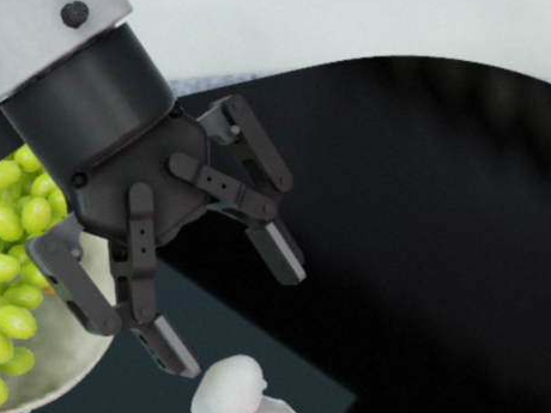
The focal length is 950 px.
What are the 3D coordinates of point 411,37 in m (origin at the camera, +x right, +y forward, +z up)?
(0.210, 1.475, 0.260)

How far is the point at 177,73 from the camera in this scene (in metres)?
1.410

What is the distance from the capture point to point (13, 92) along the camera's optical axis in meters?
0.451

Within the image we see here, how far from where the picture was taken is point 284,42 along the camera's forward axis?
57.30 inches

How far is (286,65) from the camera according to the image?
1.430 metres

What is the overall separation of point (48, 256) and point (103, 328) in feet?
0.144

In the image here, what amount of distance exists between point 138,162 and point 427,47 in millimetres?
1062

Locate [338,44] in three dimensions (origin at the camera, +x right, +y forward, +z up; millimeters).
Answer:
(96, 1459, 247)

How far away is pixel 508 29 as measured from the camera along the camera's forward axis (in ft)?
4.908

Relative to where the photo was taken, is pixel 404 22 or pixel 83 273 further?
pixel 404 22

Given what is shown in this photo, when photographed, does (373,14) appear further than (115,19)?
Yes

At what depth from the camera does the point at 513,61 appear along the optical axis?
4.787ft

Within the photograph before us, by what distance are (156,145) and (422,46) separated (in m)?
1.052

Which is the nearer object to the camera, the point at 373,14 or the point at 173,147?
the point at 173,147

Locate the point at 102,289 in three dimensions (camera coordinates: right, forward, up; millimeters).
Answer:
(-141, 768, -67)

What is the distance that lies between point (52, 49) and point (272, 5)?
1105 mm

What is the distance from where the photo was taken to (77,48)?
0.439 metres

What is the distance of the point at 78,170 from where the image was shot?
18.00 inches

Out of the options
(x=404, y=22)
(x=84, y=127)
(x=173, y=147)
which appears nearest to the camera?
(x=84, y=127)

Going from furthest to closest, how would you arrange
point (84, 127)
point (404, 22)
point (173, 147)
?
point (404, 22), point (173, 147), point (84, 127)

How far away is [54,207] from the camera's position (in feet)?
2.371

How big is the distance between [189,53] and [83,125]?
101.4 centimetres

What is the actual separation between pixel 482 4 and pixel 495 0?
2.4 centimetres
